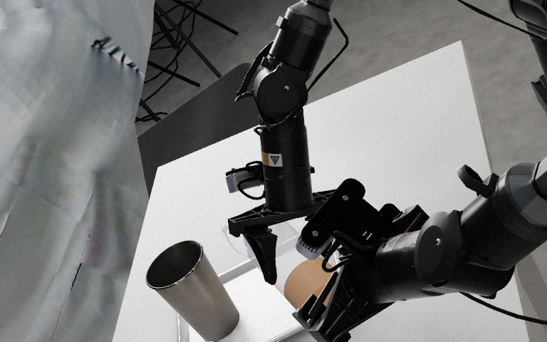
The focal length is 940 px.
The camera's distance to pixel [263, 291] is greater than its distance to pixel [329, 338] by 0.45 meters.
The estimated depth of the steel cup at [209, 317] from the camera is 1.23 meters.
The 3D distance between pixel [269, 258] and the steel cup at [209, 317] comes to 0.15 meters.
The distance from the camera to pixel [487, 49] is 2.96 meters.
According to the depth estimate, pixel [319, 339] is 0.84 meters from the camera.
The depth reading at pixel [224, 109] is 2.97 meters.
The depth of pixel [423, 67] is 1.55 meters.
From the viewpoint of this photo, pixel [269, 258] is 1.13 meters away.
